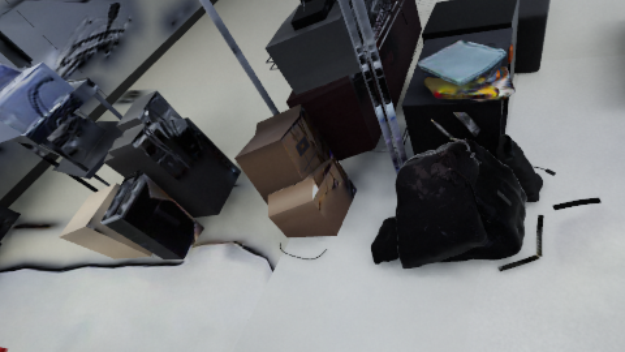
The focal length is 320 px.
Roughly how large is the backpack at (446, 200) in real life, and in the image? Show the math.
Physical span ≈ 48.2 cm
Edge pixels: (395, 206), (525, 193)
Span in the image = √((525 − 395)² + (206 − 193)²) = 131 px
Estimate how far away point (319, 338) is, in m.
1.25
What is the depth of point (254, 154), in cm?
127.2
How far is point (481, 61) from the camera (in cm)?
102.5
